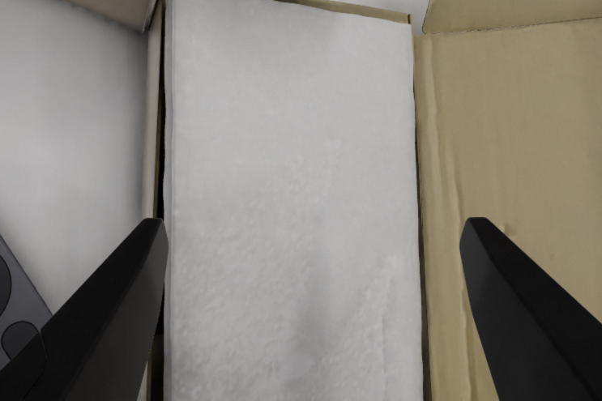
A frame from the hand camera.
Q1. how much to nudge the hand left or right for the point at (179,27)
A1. Left by 0.045 metres.

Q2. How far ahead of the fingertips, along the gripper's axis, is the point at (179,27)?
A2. Approximately 0.087 metres.

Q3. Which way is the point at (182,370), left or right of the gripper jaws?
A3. Left.

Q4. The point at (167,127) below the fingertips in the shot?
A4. No.

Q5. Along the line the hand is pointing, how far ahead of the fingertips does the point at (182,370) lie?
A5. Approximately 0.010 metres.

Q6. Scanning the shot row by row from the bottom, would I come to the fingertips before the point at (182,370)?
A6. No.

